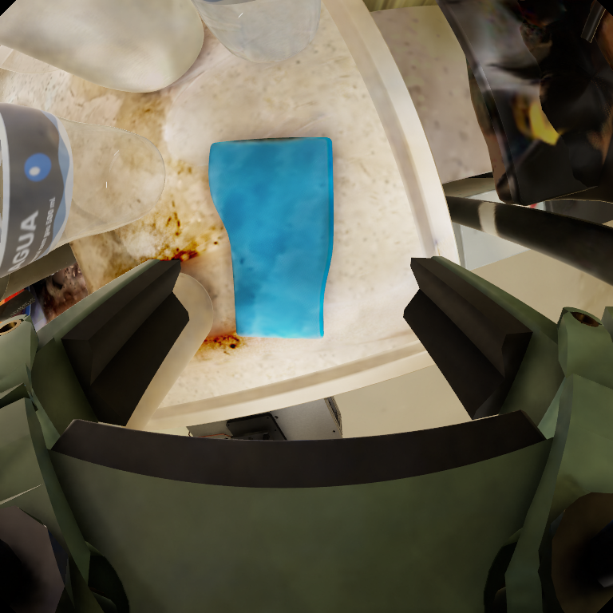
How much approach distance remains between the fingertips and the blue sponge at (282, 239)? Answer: About 0.072 metres.
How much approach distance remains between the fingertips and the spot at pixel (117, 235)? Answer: About 0.111 metres.
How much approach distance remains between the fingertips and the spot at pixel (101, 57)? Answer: About 0.031 metres.
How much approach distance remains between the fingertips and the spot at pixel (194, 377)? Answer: About 0.102 metres.
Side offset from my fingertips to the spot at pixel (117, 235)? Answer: Around 0.144 metres left.
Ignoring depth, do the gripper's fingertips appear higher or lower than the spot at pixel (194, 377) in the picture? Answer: The gripper's fingertips are higher in the picture.
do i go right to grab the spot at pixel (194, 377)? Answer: nope
